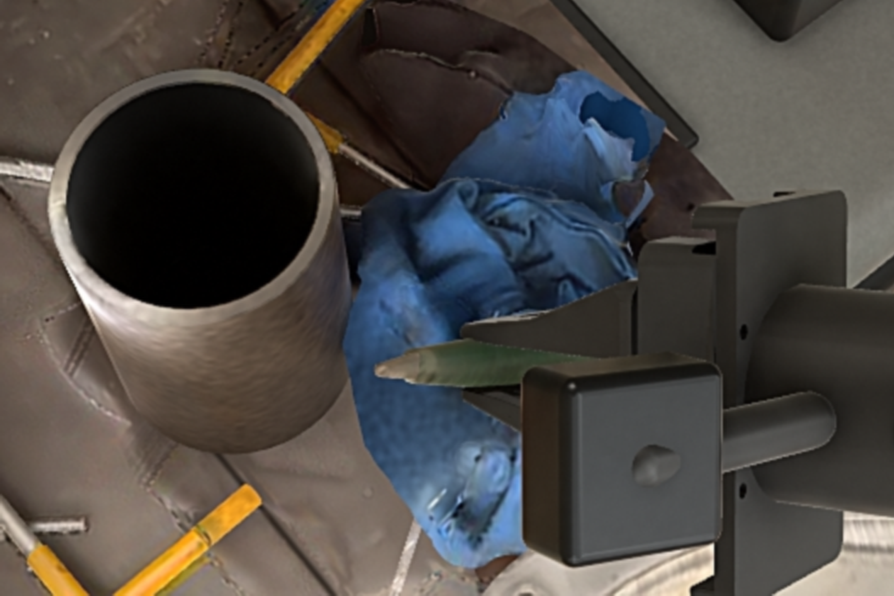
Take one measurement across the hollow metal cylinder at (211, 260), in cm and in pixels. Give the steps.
Actual span: about 9.4 cm
Opposite edges: (90, 318), (338, 200)
Apparent span = sqrt((338 - 90)^2 + (318 - 200)^2) = 275 px
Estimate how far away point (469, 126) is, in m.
0.838
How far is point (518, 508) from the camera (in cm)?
73.6
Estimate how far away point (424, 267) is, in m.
0.766
